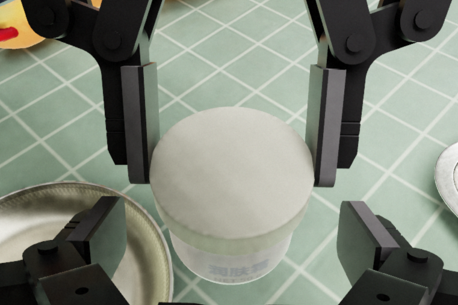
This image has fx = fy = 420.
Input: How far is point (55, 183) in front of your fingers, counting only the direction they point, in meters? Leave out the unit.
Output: 0.098
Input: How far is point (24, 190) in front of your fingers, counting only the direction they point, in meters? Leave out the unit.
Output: 0.094
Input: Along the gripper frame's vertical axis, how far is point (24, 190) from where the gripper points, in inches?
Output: 0.9 down
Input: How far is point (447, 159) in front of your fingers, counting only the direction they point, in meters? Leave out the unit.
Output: 0.113
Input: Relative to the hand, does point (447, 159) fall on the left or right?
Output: right
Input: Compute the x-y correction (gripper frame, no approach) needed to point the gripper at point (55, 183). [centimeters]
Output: 10.7 to the left / 2.1 down
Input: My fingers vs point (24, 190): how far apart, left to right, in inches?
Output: 4.9 to the left
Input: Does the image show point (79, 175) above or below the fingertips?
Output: above
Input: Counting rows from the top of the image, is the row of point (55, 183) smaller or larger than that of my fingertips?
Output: smaller
